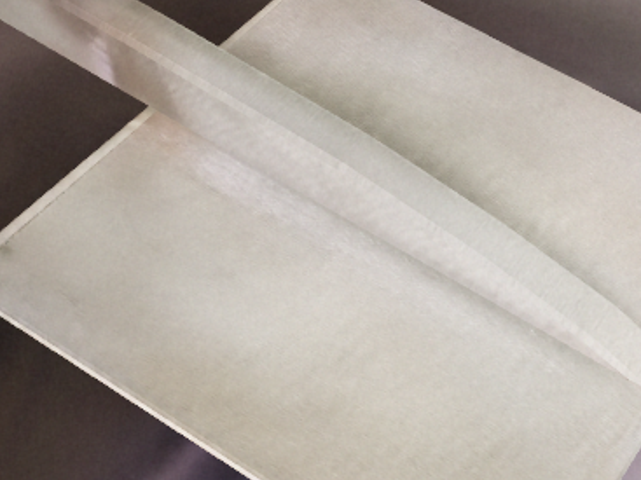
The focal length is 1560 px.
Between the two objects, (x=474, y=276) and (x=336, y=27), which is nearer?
(x=474, y=276)

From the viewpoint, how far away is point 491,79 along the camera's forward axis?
535 mm

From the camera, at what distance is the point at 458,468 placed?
0.428 metres

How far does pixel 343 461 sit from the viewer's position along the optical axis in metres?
0.426

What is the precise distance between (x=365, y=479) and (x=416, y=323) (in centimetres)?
5.7

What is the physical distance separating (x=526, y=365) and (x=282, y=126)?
10.4cm

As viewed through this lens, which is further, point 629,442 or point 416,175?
point 416,175

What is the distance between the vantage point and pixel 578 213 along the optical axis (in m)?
0.497

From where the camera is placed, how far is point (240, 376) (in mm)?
441

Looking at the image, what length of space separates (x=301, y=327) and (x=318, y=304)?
0.010 m

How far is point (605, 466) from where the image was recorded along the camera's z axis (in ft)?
1.424

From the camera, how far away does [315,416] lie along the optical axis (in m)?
0.435

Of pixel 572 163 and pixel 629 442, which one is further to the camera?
pixel 572 163

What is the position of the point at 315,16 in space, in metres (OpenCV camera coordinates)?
(-0.002, -0.079, 0.546)

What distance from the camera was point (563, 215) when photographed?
19.52 inches

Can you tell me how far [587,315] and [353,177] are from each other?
8.1 cm

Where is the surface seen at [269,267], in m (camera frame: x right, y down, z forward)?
(-0.015, 0.008, 0.468)
